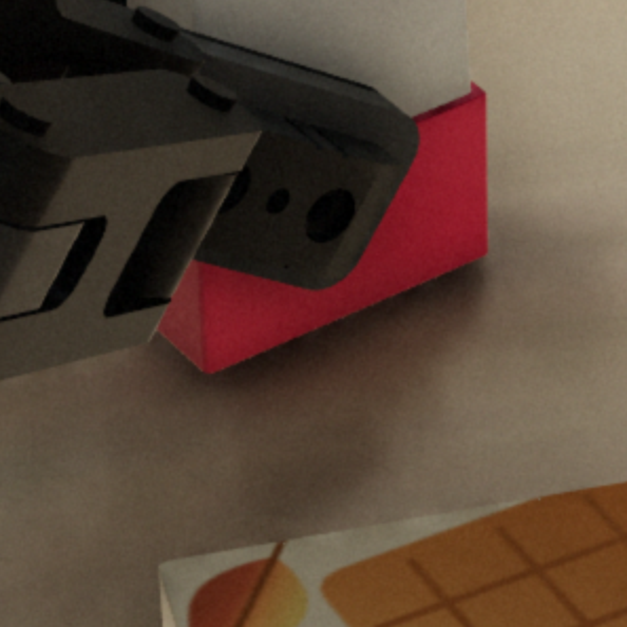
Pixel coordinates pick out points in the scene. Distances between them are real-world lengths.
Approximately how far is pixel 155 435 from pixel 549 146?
69 millimetres

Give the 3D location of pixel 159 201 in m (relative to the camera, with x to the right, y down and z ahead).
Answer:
(-0.014, -0.010, 0.430)

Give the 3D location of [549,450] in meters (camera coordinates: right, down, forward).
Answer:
(0.025, 0.015, 0.498)

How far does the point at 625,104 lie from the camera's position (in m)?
0.550

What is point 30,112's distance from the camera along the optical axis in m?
0.402

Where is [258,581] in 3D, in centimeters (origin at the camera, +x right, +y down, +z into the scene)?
(-0.5, 2.3, 39.7)

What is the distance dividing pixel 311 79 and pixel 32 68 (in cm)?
3.1

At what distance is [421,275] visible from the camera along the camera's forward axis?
1.699 feet

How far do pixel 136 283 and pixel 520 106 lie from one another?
11.3cm

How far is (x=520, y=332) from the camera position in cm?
51.5

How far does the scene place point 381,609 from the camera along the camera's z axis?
1.291 ft

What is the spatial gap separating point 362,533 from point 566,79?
0.162m

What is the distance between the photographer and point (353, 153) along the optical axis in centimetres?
48.4

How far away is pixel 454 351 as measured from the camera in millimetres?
512

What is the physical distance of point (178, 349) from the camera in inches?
20.26

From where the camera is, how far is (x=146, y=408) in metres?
0.506
